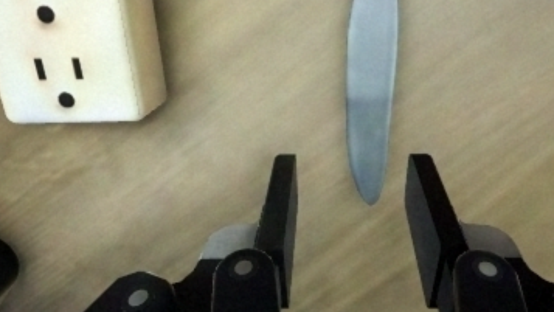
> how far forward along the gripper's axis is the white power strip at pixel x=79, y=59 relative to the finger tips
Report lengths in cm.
2.3 centimetres
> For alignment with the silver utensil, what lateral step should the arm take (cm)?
right 0.7 centimetres
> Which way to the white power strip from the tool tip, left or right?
left
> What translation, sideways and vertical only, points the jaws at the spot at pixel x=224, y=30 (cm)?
left 4.9 centimetres, then up 3.3 centimetres
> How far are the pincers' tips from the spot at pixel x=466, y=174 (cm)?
7.3 centimetres
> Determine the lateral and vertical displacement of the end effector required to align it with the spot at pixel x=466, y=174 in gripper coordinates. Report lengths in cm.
right 5.3 centimetres, then down 3.0 centimetres
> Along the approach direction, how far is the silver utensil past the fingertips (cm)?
4.5 centimetres
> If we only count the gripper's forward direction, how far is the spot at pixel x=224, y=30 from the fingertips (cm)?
5.1 centimetres
